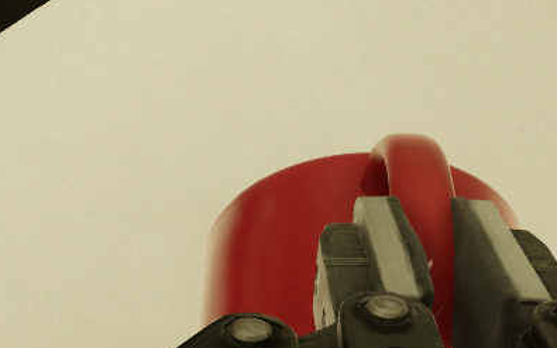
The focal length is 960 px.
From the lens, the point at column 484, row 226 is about 0.154 m away.
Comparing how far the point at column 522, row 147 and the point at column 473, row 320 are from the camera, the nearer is the point at column 473, row 320.
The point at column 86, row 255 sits 0.309 m from the camera.
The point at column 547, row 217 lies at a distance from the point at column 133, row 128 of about 0.147 m.
